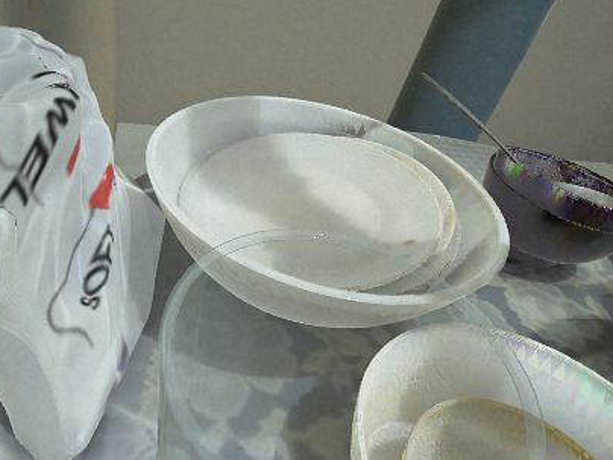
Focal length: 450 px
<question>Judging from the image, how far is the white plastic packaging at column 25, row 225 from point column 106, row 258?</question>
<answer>~4.8 cm</answer>
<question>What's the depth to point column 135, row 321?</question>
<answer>22.5 cm.</answer>
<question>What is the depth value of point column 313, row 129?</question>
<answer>34.5 cm or so.</answer>
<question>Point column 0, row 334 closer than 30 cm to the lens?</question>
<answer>Yep.</answer>
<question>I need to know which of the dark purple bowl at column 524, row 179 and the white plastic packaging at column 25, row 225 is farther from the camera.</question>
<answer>That's the dark purple bowl.</answer>
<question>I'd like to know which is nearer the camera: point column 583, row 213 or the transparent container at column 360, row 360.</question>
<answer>The transparent container at column 360, row 360 is the nearer one.</answer>
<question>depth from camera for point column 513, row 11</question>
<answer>It's about 77.5 cm away.</answer>
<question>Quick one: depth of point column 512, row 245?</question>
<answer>It's roughly 38.5 cm from the lens.</answer>
